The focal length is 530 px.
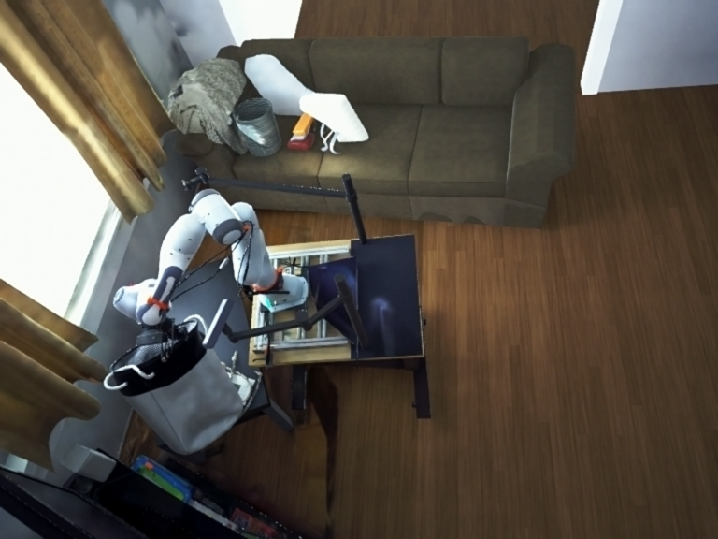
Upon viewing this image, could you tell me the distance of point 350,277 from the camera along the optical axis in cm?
237.6

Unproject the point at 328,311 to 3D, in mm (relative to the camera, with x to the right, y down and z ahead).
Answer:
(-104, 143, 1835)

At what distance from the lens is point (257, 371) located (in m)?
2.586

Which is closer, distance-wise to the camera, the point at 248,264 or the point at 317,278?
the point at 248,264

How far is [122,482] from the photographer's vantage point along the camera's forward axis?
232.2cm

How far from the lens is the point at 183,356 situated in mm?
2105

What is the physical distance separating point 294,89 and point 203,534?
245.0cm

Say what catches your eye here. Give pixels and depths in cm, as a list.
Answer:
- mesh basket (254,117): 330.5 cm
- white box (89,465): 220.8 cm

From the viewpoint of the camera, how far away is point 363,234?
245.0cm

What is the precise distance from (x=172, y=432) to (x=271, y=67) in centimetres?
211.2

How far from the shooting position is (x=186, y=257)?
1802 millimetres

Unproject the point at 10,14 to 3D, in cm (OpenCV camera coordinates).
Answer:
(-126.0, -92.2, 193.3)

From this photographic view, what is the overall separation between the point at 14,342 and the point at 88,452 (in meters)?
0.536

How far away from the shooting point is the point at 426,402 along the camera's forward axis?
9.042ft

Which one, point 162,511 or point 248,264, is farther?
point 162,511

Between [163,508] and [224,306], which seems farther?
[163,508]

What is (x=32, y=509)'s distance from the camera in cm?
163.7

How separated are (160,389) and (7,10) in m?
1.494
